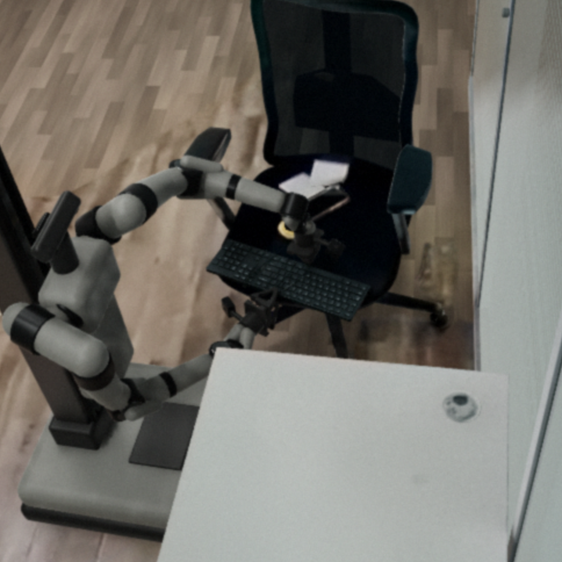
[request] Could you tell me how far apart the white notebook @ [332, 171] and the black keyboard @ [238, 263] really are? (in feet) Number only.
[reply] 1.4
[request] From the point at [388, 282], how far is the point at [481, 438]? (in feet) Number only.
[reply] 2.5
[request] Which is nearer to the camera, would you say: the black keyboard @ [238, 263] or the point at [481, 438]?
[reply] point at [481, 438]
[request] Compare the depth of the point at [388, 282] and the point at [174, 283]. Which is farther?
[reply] point at [174, 283]
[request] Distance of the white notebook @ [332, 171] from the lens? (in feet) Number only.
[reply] 8.6
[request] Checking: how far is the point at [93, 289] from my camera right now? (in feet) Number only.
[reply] 6.2
